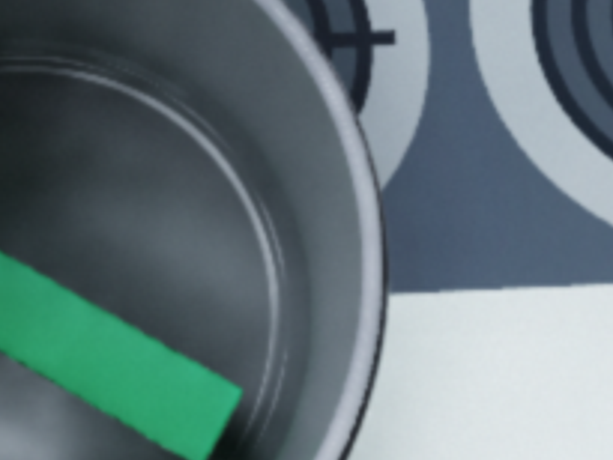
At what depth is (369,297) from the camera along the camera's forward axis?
16.6 cm

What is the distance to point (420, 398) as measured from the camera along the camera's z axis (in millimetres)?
260

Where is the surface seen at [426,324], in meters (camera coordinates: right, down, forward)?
(0.026, 0.021, 0.264)

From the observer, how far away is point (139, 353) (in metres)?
0.192

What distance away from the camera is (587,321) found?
0.877ft

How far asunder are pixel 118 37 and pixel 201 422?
0.079m

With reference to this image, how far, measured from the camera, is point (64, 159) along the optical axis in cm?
22.7

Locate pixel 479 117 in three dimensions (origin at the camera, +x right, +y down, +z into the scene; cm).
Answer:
(4.0, -2.6, 27.7)

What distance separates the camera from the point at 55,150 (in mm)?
227

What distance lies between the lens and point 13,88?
0.751ft

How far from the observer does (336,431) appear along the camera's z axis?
16.1 cm

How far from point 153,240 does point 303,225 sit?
3.1cm

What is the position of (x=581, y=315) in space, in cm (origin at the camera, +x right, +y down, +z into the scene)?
(6.1, 1.9, 26.8)

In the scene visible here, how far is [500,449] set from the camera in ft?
0.848

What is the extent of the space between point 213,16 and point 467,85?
10.2 centimetres
